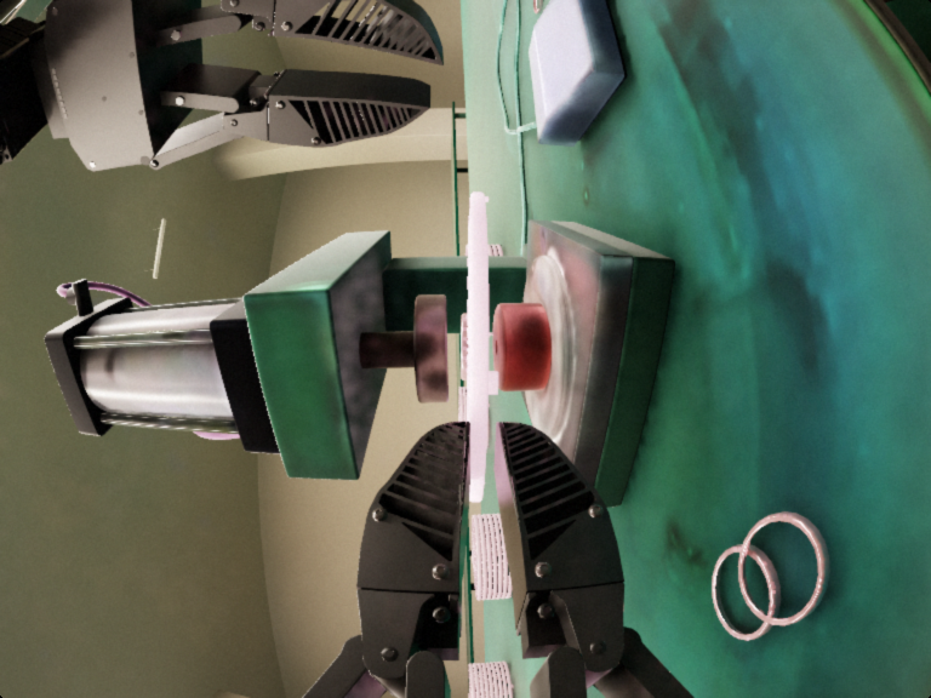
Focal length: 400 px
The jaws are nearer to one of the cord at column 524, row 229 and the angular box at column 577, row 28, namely the angular box.
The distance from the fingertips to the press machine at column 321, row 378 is 0.08 metres.
